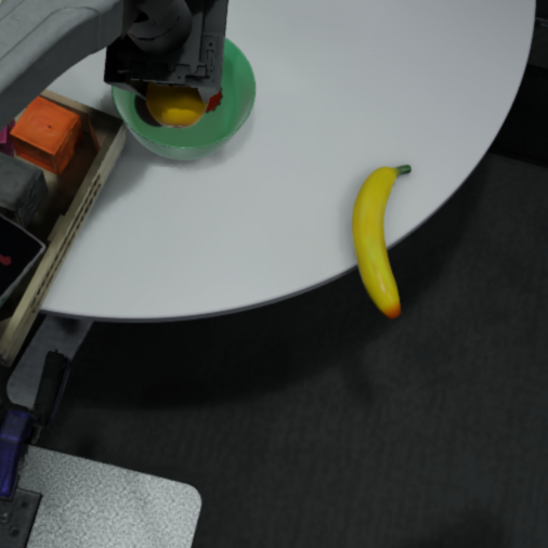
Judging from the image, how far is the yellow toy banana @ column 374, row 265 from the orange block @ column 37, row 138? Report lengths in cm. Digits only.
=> 38.2
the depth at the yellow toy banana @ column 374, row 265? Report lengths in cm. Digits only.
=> 103.0
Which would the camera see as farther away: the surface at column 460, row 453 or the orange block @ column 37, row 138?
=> surface at column 460, row 453
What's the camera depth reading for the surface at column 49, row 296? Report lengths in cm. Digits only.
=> 101.5
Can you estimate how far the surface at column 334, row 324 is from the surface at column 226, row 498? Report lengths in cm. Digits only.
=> 37.4
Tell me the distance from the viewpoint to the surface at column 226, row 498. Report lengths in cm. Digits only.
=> 168.8
